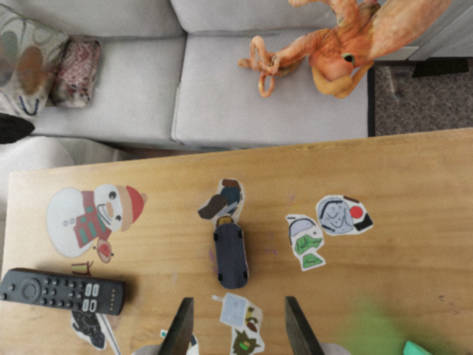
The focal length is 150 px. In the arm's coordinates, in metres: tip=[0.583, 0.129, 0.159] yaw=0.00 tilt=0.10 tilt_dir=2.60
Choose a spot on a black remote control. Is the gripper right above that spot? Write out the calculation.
Black remote control: pixel (83, 300)
Where the gripper would land: (243, 264)
Gap right in the image ≈ -0.186 m
Gap up in the image ≈ -0.051 m
Image right, in the arm's axes = (cos(yaw), sin(yaw)) = (cos(0.00), sin(0.00)) = (1.000, 0.000)
Image up, in the arm's axes = (-sin(yaw), cos(yaw)) = (0.000, 1.000)
Move = gap right × image right + gap up × image up = -0.186 × (1.000, 0.000) + (-0.051) × (0.000, 1.000) = (-0.186, -0.051) m
Goal = tip + move = (0.583, 0.129) + (-0.186, -0.051) = (0.397, 0.078) m
Distance to move = √((-0.186)² + (-0.051)²) = 0.193 m
Lined up (within 0.02 m)? 0.193 ≥ 0.02, so no
